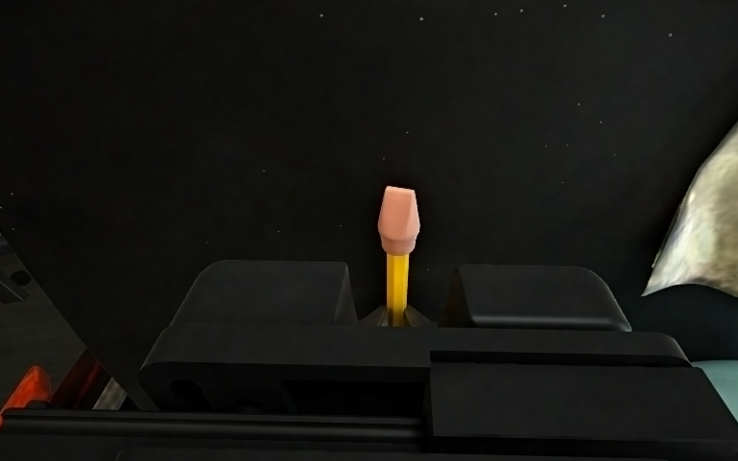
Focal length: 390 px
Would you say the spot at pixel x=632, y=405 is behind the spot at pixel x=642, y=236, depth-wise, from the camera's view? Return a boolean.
False
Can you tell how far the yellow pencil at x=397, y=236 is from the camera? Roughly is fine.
12 centimeters
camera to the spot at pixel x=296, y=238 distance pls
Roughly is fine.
14 centimeters
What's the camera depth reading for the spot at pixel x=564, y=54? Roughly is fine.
10 centimeters
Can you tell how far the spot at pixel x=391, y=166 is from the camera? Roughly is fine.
12 centimeters
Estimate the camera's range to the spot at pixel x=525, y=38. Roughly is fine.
9 centimeters
